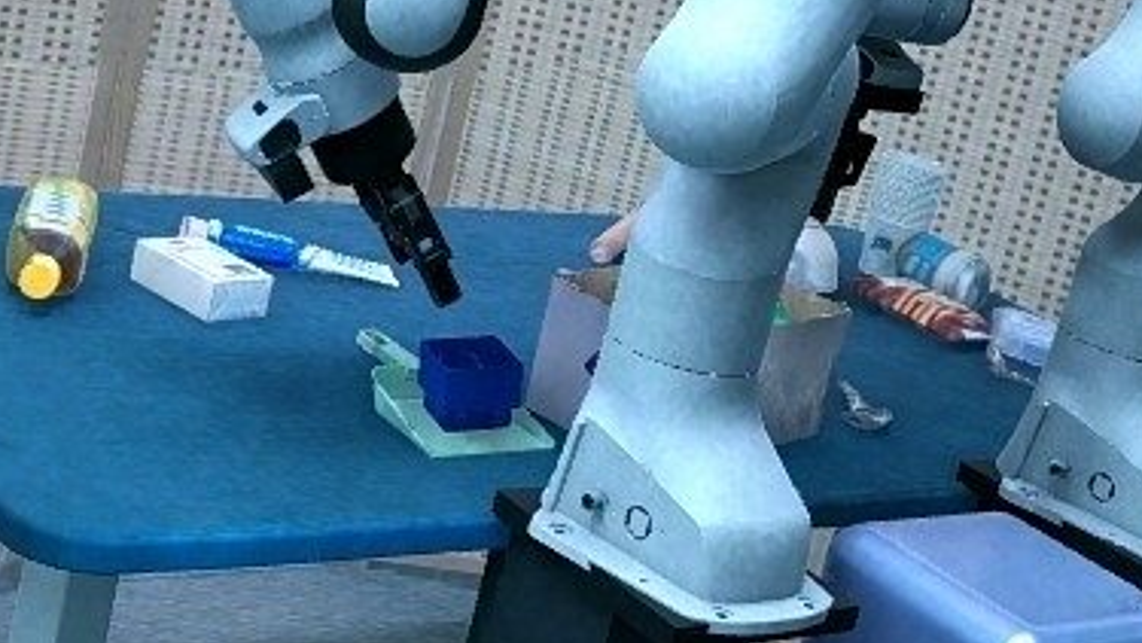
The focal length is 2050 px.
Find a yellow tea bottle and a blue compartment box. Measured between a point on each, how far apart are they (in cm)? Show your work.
Yellow tea bottle: pixel (59, 217), depth ≈ 169.4 cm
Blue compartment box: pixel (473, 382), depth ≈ 158.2 cm
Offset across the image ≈ 36.4 cm
Depth offset = 169.4 - 158.2 = 11.2 cm
Distance = sqrt(offset across the image^2 + depth offset^2) = sqrt(36.4^2 + 11.2^2) = 38.1 cm
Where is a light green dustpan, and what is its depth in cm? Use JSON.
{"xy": [397, 397], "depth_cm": 163.6}
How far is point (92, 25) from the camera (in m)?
2.624
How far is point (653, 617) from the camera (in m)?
1.322
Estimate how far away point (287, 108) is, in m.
1.454
